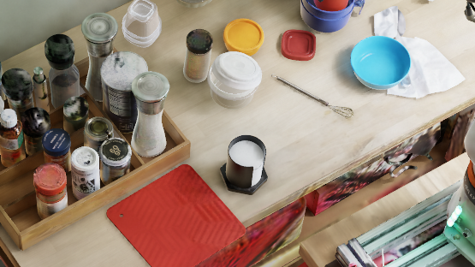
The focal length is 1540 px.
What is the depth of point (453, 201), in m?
2.819
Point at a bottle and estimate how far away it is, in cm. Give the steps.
Position in the image: (53, 52)
Endpoints: (48, 72), (76, 68)
Apparent size = √((76 - 48)² + (72 - 68)²) = 28 px
True size ≈ 5.1 cm
Distance from the camera = focal length · true size / apparent size = 1540 · 5.1 / 28 = 280.5 cm
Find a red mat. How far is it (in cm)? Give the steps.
Position in the image: (184, 210)
Endpoints: (134, 248), (217, 195)
Apparent size = √((217 - 134)² + (248 - 195)²) = 98 px
True size ≈ 18.4 cm
Distance from the camera = focal length · true size / apparent size = 1540 · 18.4 / 98 = 289.1 cm
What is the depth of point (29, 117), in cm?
273.3
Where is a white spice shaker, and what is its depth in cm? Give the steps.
Position in the image: (81, 167)
Endpoints: (71, 174), (99, 172)
Apparent size = √((99 - 71)² + (174 - 172)²) = 28 px
True size ≈ 4.7 cm
Distance from the camera = focal length · true size / apparent size = 1540 · 4.7 / 28 = 258.5 cm
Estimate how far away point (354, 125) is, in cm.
291.0
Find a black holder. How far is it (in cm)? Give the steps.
Position in the image: (237, 180)
Endpoints: (243, 135), (243, 194)
Apparent size = 194 - 135 = 59 px
True size ≈ 10.9 cm
Distance from the camera = focal length · true size / apparent size = 1540 · 10.9 / 59 = 284.5 cm
